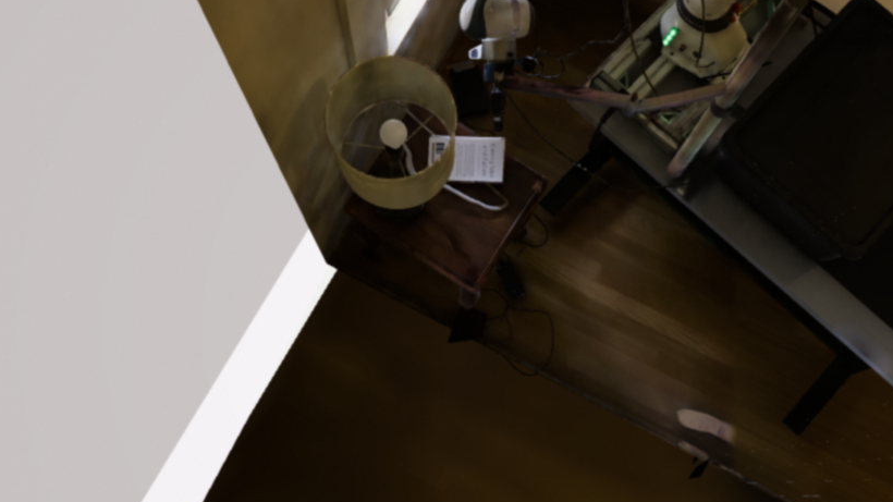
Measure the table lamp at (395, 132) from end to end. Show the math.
True size ≈ 32.4 cm
Opposite edges: (340, 77), (445, 182)
Size in pixels = √((445 − 340)² + (182 − 77)²) = 148 px
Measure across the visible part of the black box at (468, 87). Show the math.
True size ≈ 18.4 cm
Opposite edges: (462, 62), (475, 114)
Size in pixels = √((475 − 462)² + (114 − 62)²) = 54 px
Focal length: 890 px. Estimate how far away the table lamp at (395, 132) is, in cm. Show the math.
Depth = focal length × true size ÷ size in pixels = 890 × 32.4 ÷ 148 = 194.8 cm
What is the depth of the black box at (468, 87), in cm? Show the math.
Depth = focal length × true size ÷ size in pixels = 890 × 18.4 ÷ 54 = 303.3 cm
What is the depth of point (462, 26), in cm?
215.9
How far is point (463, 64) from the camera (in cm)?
294.7
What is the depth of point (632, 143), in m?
2.085
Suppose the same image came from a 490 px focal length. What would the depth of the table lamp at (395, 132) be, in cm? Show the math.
Depth = focal length × true size ÷ size in pixels = 490 × 32.4 ÷ 148 = 107.3 cm
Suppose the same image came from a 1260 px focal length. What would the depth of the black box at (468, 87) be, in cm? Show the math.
Depth = focal length × true size ÷ size in pixels = 1260 × 18.4 ÷ 54 = 429.3 cm
